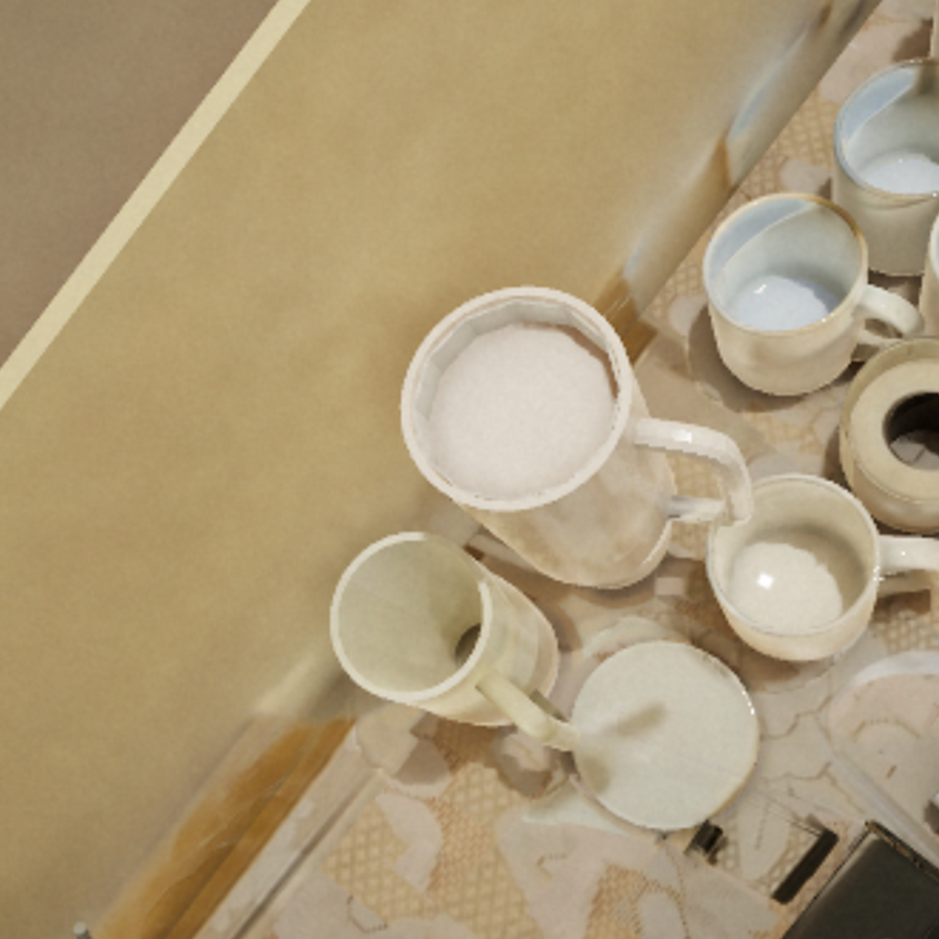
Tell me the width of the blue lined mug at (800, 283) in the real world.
around 8.6 centimeters
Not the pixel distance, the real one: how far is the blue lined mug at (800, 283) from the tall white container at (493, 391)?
around 28.0 centimeters
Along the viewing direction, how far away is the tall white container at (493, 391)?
around 51.6 centimeters
